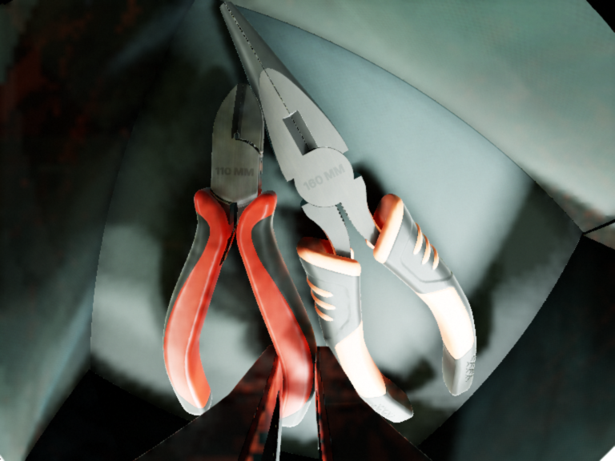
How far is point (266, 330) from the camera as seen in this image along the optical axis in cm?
10.6

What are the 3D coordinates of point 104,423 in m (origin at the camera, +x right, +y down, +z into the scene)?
(-0.095, 0.090, 0.094)

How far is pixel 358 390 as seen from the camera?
9.5cm

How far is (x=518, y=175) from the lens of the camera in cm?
9.0

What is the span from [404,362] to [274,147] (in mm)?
100

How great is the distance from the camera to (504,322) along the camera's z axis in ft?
0.358

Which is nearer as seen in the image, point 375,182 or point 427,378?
point 375,182

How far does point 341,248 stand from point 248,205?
29 mm

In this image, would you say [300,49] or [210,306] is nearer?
[300,49]

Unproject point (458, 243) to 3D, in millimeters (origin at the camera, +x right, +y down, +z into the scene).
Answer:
(55, 5, 97)

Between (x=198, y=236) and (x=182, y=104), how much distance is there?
4.5cm

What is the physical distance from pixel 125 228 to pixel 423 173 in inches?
4.16

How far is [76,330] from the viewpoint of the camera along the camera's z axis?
9.2cm

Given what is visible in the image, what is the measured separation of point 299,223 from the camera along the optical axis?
0.309ft

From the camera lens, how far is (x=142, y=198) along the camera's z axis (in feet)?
0.297

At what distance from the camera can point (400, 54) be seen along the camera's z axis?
0.214 ft

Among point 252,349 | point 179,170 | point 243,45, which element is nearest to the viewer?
point 243,45
